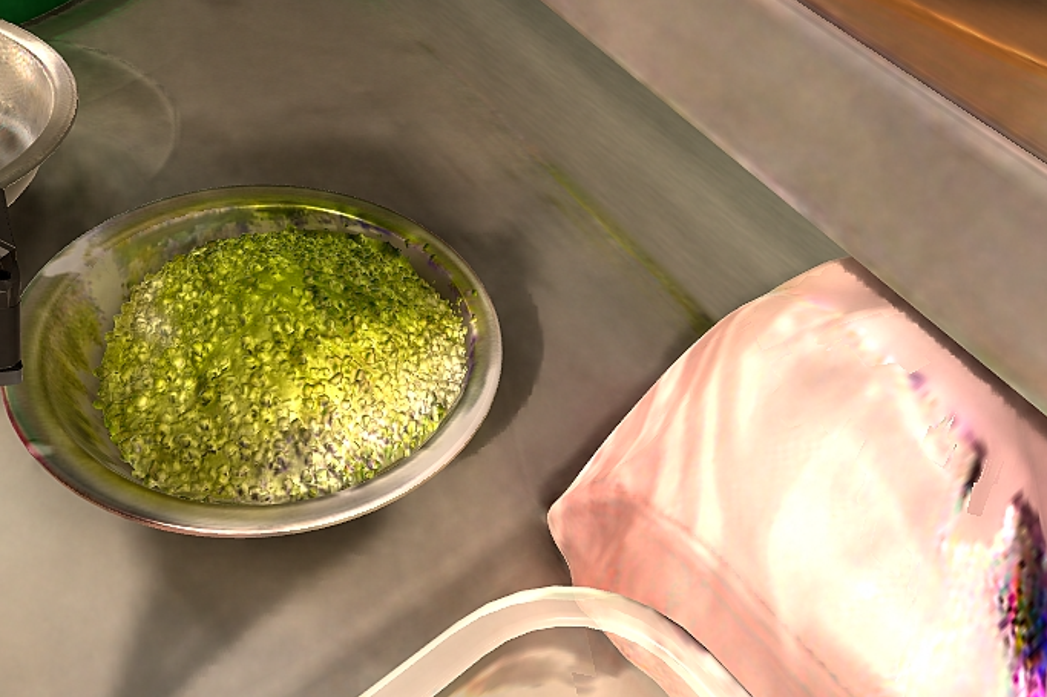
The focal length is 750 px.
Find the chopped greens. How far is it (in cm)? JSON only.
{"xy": [241, 328], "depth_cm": 28.1}
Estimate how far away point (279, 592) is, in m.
0.278
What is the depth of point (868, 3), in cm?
17.9
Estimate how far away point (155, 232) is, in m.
0.325
